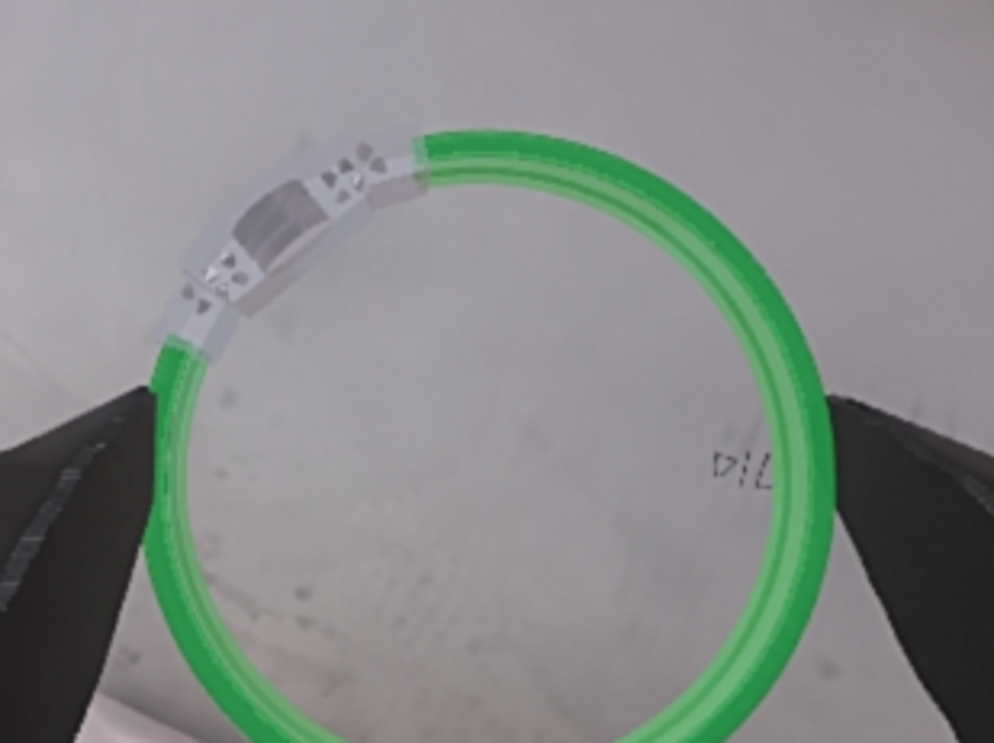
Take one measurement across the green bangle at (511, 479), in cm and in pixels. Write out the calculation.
Actual size ≈ 7.7 cm
Edges: (155, 465), (835, 493)
Size in the image = √((835 - 155)² + (493 - 465)²) = 681 px
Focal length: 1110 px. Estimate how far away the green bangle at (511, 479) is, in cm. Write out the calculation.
Distance = focal length × actual size / size in the image = 1110 × 7.7 / 681 = 12.6 cm
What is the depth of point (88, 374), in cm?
19.4
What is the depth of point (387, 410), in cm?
19.4
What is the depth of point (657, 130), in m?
0.199
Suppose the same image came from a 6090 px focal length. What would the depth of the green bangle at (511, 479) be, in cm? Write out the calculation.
Distance = focal length × actual size / size in the image = 6090 × 7.7 / 681 = 68.9 cm
